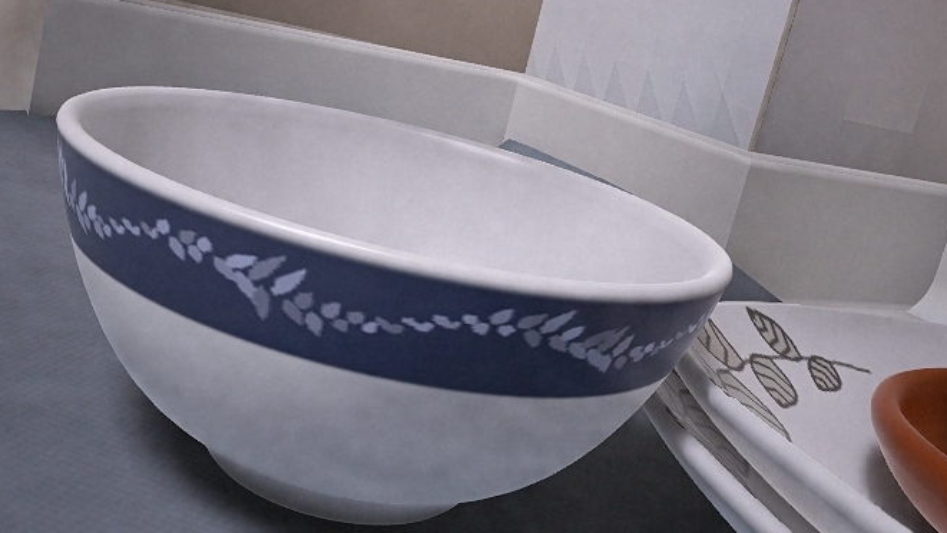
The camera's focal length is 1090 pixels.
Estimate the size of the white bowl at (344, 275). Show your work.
True size ≈ 9.0 cm
Opposite edges: (74, 248), (653, 393)
Apparent size = √((653 − 74)² + (393 − 248)²) = 597 px
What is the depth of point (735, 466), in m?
0.211
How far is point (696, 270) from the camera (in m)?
0.198
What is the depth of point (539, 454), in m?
0.166
